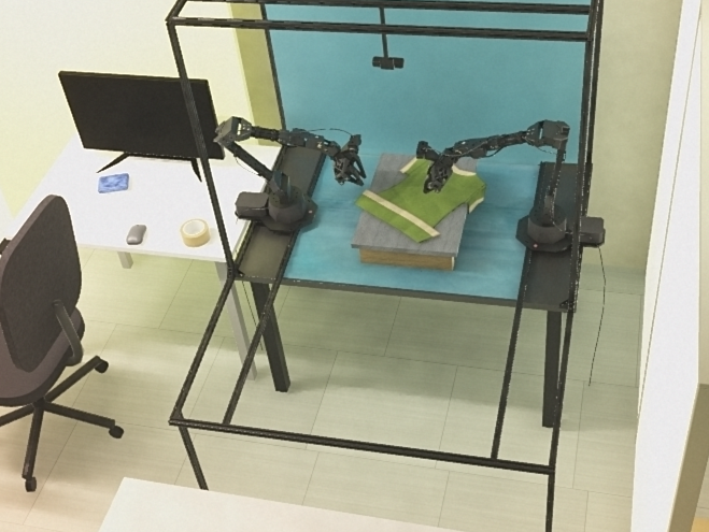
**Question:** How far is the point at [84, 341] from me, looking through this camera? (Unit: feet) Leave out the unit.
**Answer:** 14.6

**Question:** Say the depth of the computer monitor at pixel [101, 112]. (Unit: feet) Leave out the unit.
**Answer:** 12.9

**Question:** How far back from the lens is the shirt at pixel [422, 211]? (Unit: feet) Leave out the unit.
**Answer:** 11.7

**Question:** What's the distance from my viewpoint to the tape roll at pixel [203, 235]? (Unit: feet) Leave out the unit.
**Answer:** 12.1

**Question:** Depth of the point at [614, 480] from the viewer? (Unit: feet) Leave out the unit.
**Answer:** 12.1

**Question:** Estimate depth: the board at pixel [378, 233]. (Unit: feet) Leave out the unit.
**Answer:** 11.5

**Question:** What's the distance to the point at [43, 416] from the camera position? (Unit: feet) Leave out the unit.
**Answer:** 13.7

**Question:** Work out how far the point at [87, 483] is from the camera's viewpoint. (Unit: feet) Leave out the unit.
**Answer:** 12.8

